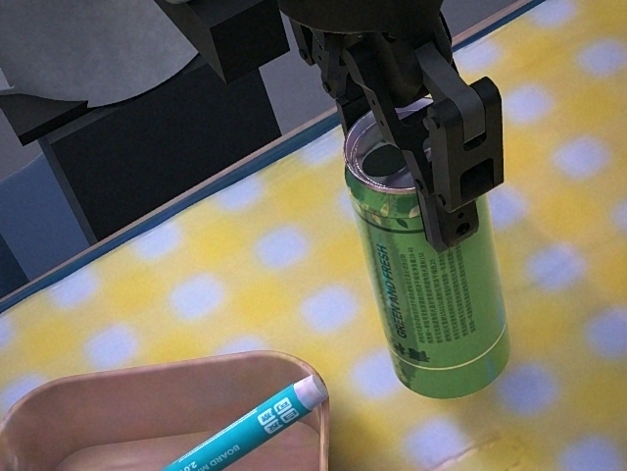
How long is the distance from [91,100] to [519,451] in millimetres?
382

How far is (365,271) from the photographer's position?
92.3 cm

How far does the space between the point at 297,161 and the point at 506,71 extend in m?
0.133

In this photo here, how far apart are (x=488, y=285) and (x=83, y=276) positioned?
0.303 m

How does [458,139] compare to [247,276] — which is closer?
[458,139]

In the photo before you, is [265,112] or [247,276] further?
[265,112]

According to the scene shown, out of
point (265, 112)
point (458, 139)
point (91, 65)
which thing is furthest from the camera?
point (265, 112)

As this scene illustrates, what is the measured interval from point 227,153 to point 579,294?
32.4 cm

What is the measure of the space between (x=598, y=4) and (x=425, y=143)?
35.3 centimetres

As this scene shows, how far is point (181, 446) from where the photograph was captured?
86.7 cm

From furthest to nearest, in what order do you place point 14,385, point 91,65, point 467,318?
point 91,65 → point 14,385 → point 467,318

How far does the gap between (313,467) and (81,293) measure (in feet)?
0.641

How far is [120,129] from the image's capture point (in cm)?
107.2

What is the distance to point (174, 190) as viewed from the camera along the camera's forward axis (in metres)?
1.124

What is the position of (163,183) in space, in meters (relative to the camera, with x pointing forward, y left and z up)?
(1.116, 0.098, 0.034)

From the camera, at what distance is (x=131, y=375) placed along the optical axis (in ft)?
2.772

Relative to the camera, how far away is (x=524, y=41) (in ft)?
3.323

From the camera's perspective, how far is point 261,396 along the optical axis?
0.852 m

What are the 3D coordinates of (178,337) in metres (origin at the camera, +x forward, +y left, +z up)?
(0.923, 0.073, -0.055)

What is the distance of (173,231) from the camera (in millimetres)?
977

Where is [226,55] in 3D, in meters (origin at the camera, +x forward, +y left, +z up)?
(0.567, 0.029, 0.060)

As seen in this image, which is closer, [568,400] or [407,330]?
[407,330]

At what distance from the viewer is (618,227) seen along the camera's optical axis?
2.961 ft
